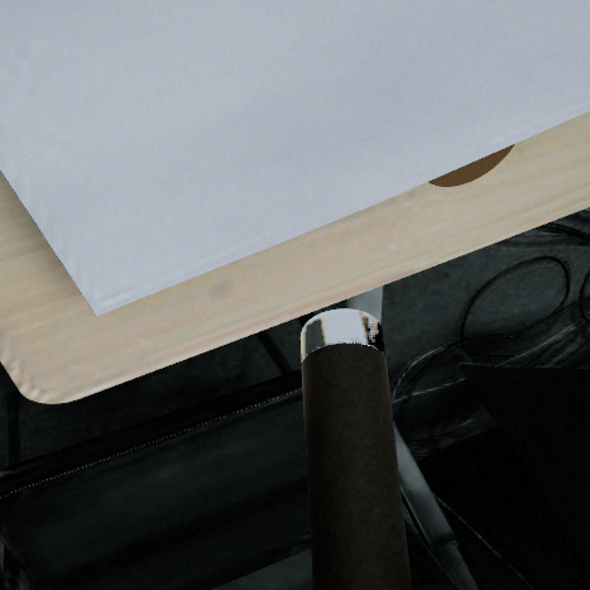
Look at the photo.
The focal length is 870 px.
Relative to the camera, the surface at 392,228 sits at a depth of 45 cm.
From the lens, the folding chair at 102,538 is about 100 cm away.
From where the picture was taken, the surface at 123,118 is about 31 cm away.
Weighing the surface at 281,516 against the surface at 52,186 for camera distance, the nearer is the surface at 52,186.
